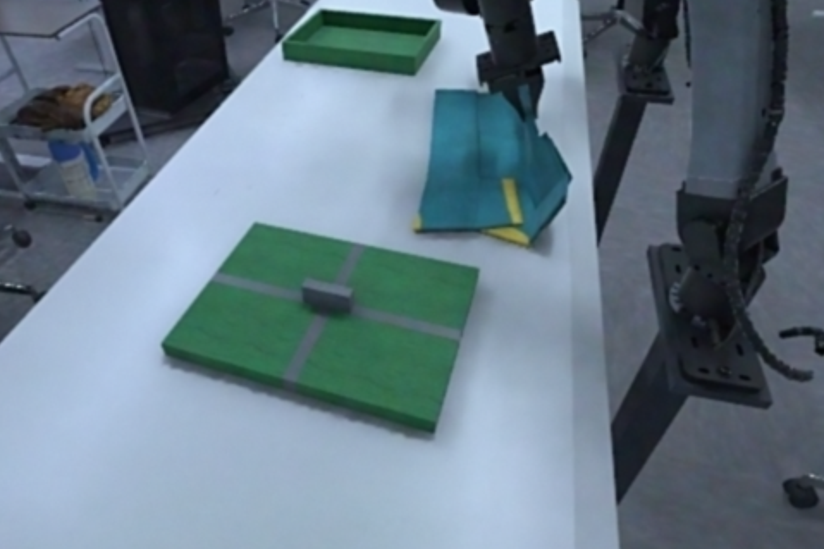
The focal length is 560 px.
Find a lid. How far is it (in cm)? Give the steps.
Location: (284, 300)
Edge pixels: (209, 280), (457, 351)
Size in the image = √((457 - 209)² + (351 - 280)²) = 258 px
Physical size ≈ 29.6 cm
Distance from the camera = focal length × physical size / size in the image = 560 × 29.6 / 258 = 64.2 cm
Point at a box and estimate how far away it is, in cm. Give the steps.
Location: (367, 52)
Edge pixels: (289, 35), (433, 48)
Size in the image = √((433 - 289)² + (48 - 35)²) = 145 px
Physical size ≈ 30.3 cm
Distance from the camera = focal length × physical size / size in the image = 560 × 30.3 / 145 = 117.0 cm
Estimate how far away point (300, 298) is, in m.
0.632
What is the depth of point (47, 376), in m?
0.590
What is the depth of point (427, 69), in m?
1.116
